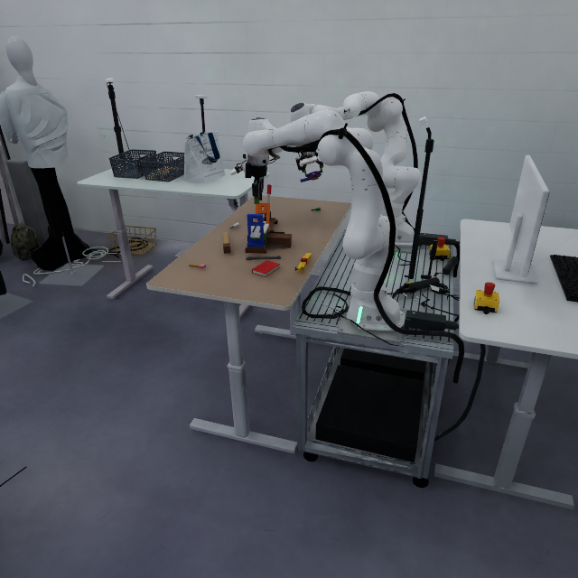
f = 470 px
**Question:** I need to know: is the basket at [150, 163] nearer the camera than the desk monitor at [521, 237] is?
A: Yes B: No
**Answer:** B

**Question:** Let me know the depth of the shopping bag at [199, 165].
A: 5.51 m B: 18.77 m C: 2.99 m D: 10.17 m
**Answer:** C

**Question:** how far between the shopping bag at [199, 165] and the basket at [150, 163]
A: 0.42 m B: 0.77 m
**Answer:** A

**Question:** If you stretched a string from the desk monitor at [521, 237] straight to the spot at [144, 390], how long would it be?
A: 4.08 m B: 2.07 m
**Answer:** B

